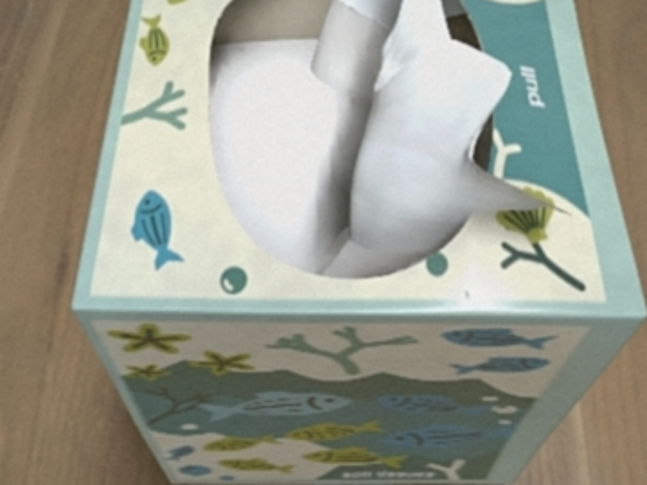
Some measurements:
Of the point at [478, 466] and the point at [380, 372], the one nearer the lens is the point at [380, 372].
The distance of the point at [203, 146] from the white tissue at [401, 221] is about 47 millimeters.
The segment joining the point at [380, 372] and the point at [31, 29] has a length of 384 millimeters.
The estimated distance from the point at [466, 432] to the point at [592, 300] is 82 millimeters.
